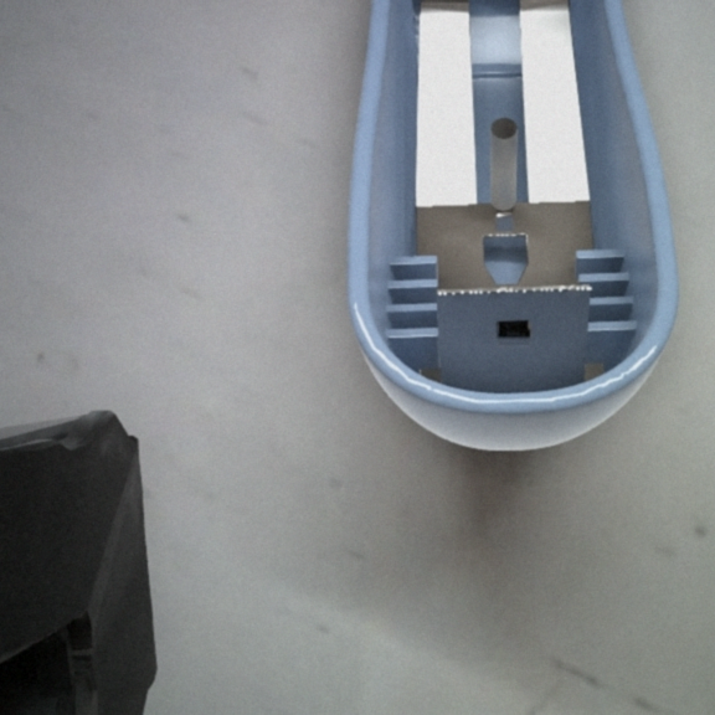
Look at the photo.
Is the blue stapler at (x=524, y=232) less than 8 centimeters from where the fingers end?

Yep.

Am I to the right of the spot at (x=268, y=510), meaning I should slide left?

Yep.

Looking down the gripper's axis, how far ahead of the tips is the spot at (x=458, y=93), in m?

Around 0.06 meters to go.

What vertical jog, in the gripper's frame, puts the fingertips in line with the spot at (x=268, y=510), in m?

Shift 0.03 meters down.

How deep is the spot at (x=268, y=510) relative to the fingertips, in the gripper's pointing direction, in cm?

About 6 centimeters.

